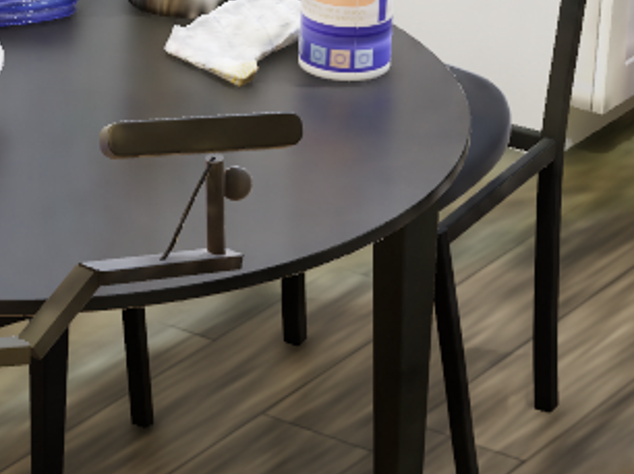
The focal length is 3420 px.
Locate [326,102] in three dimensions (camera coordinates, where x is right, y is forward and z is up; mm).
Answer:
(10, 3832, 151)

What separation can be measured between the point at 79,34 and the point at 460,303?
4.258 ft

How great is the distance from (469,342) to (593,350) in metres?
0.183

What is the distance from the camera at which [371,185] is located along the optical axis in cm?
362.7

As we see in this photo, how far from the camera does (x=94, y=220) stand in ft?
11.520

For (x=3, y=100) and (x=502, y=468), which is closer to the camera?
(x=3, y=100)

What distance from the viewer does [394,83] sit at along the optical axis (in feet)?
12.773

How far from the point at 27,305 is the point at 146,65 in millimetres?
637

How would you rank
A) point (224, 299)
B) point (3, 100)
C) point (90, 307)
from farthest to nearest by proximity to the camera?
point (224, 299)
point (3, 100)
point (90, 307)

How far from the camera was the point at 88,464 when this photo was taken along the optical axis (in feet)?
15.171

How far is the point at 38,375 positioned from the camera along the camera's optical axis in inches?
176.16

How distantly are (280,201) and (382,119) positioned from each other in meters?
0.263

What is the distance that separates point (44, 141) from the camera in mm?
3692

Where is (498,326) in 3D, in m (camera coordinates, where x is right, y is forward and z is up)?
(0.269, 5.075, -0.132)

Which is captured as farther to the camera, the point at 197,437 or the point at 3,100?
the point at 197,437

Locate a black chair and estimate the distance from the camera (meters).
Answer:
[483,116], 4.503 meters

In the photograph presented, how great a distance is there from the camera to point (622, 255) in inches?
209.66

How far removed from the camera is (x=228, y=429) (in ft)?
15.538
